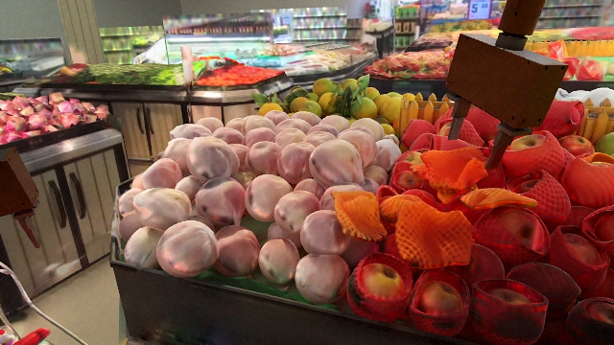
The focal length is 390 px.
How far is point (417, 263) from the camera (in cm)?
50.5
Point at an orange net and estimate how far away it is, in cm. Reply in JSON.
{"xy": [361, 207], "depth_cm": 58.1}
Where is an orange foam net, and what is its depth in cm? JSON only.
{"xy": [440, 164], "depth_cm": 61.3}
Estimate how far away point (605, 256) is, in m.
0.507
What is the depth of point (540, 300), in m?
0.480
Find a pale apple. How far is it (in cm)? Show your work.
Position in the image: (330, 168)
Edges: (310, 166), (361, 160)
Span in pixels = sqrt((361 - 310)^2 + (166 - 160)^2) = 51 px
Physical span ≈ 9.6 cm
Distance = focal length * physical span / span in pixels = 390 * 9.6 / 51 = 73.4 cm
